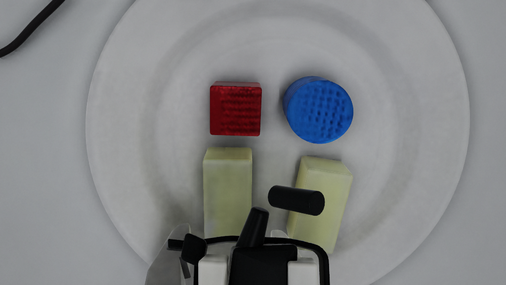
range to the black cable at (11,47) (millimeters): 140
distance camera to the red cube at (235,112) (millimeters): 133
required jaw opening for the blue cylinder at (322,101) (millimeters): 26
the red cube at (235,112) real width (millimeters): 20
